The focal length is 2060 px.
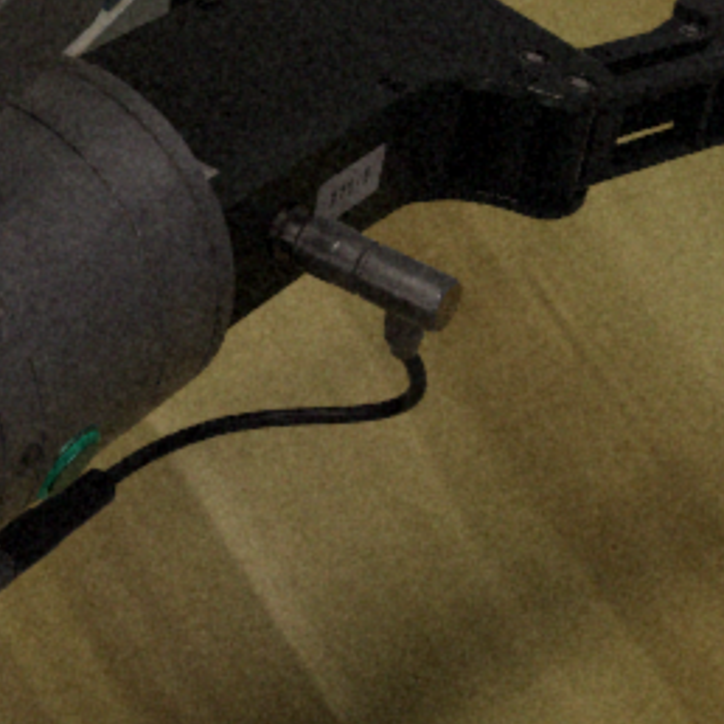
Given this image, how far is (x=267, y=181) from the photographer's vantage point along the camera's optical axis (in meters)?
0.31

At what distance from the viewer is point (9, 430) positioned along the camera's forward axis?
26.1 cm

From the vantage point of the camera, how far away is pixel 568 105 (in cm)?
34.3

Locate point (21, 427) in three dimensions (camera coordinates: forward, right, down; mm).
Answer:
(263, -43, 8)

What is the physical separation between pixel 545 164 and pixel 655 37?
0.127ft

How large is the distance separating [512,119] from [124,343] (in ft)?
0.32

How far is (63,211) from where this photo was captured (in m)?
0.27

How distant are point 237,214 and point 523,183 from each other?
0.248 feet

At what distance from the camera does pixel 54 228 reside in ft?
0.88

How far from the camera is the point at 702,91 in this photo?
14.60 inches

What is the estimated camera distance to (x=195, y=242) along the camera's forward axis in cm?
28.7

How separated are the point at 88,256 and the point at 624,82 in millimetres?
124

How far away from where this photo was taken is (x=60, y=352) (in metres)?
0.27

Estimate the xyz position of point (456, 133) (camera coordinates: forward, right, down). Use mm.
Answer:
(364, 17, -41)

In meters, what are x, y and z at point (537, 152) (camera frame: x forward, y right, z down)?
(0.364, 0.031, -0.037)

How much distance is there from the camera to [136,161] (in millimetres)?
283
